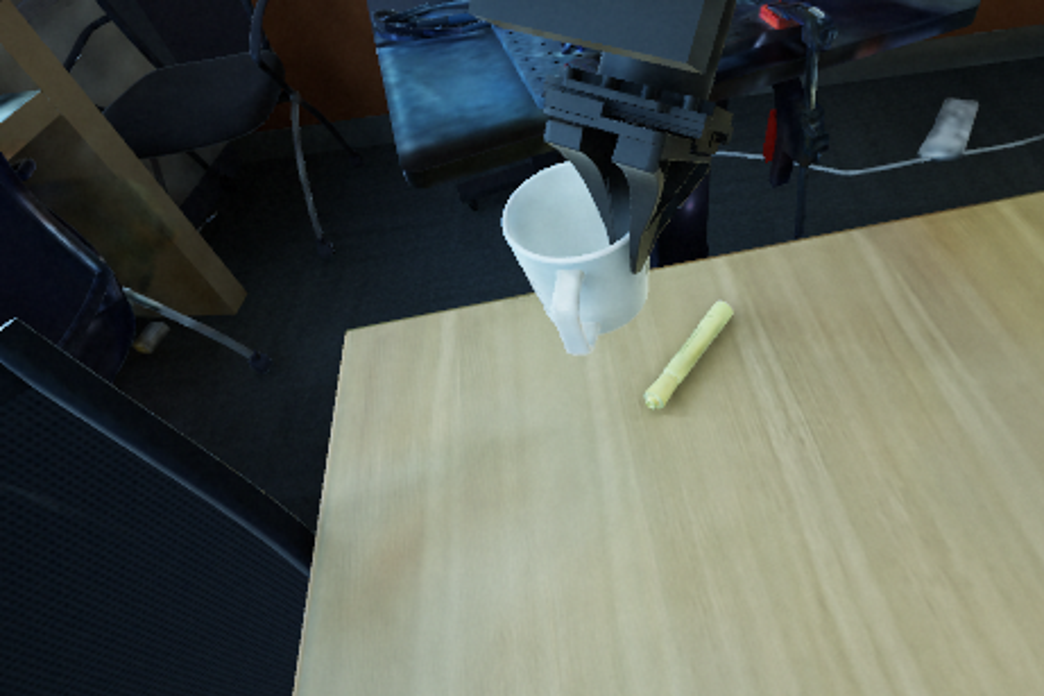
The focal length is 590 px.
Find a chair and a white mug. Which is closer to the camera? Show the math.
Chair: pixel (216, 82), depth ≈ 165.9 cm
White mug: pixel (555, 255), depth ≈ 44.3 cm
Compare the depths: 44.3 < 165.9
Closer: white mug
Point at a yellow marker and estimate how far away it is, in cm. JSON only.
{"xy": [680, 366], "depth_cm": 48.4}
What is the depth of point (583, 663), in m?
0.37
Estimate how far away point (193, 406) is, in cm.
154.8
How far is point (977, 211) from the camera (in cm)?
57.0
